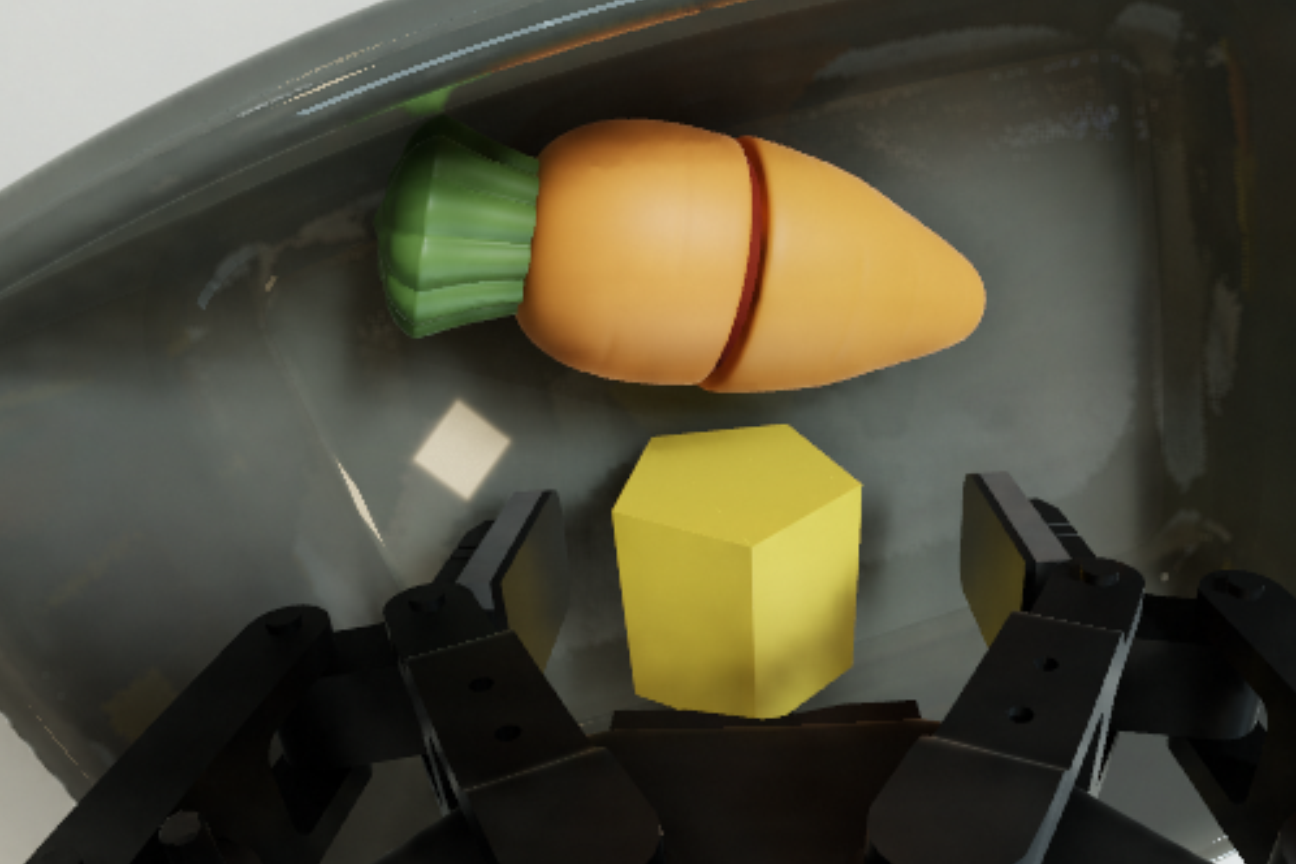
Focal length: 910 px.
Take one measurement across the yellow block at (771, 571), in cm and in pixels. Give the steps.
Physical size: about 4.0 cm
Edges: (620, 571), (858, 571)
Size in pixels = 858 - 620 = 238 px
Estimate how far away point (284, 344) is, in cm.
14.4
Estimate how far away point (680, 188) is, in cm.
10.9
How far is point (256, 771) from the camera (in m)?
0.09
